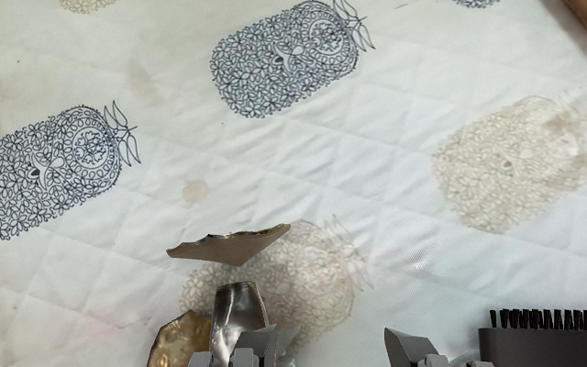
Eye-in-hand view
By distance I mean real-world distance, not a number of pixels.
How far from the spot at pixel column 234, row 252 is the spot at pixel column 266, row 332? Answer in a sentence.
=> The 3D distance between the spot at pixel column 266, row 332 and the spot at pixel column 234, row 252 comes to 109 millimeters.
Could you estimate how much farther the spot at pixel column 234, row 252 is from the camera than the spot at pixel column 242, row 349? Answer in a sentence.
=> Seen from the camera, the spot at pixel column 234, row 252 lies further off than the spot at pixel column 242, row 349 by about 146 millimeters.
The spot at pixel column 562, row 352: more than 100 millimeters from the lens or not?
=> yes
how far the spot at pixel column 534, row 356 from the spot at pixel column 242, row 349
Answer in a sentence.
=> The straight-line distance between the spot at pixel column 534, row 356 and the spot at pixel column 242, row 349 is 230 millimeters.
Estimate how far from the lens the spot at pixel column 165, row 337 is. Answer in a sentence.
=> In this image, the depth of the spot at pixel column 165, row 337 is roughly 323 millimeters.
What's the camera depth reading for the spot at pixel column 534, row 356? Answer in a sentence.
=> The range from the camera to the spot at pixel column 534, row 356 is 297 millimeters.
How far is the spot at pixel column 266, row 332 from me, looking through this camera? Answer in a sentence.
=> From where the picture was taken, the spot at pixel column 266, row 332 is about 192 millimeters away.
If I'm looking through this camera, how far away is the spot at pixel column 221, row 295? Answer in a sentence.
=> From the viewpoint of this photo, the spot at pixel column 221, row 295 is 291 millimeters away.
